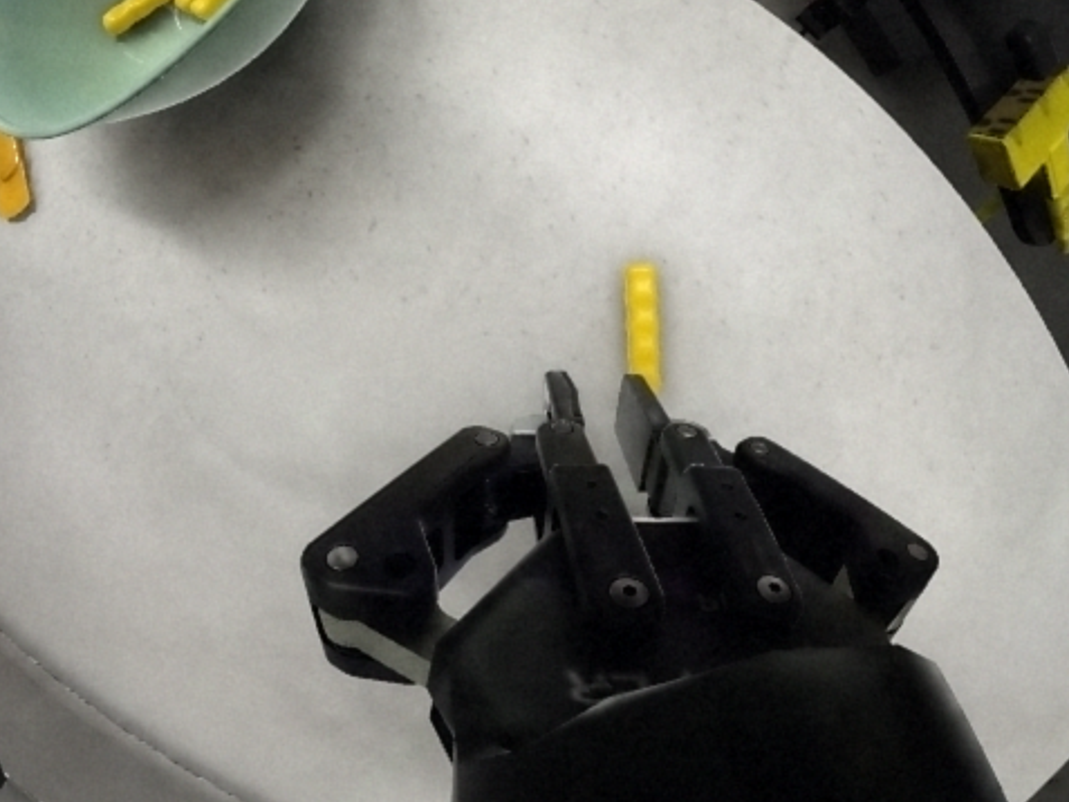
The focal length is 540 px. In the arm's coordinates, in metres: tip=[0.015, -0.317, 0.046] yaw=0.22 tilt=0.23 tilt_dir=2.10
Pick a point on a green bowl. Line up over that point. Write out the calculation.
Green bowl: at (84, 72)
Where the gripper would land: (578, 371)
Gap right in the picture ~ -0.214 m
Gap up in the picture ~ 0.146 m
Picture right, in the arm's axes = (cos(yaw), sin(yaw)) = (cos(0.22), sin(0.22)) = (0.976, 0.218)
Picture up, in the arm's axes = (-sin(yaw), cos(yaw)) = (-0.218, 0.976)
Move = gap right * picture right + gap up * picture up = -0.214 * (0.976, 0.218) + 0.146 * (-0.218, 0.976) = (-0.241, 0.096) m
Goal = tip + move = (0.015, -0.317) + (-0.241, 0.096) = (-0.226, -0.221) m
Length of the move = sqrt((-0.241)**2 + 0.096**2) = 0.259 m
Lined up before moving (within 0.02 m)? 0.259 >= 0.02, so no
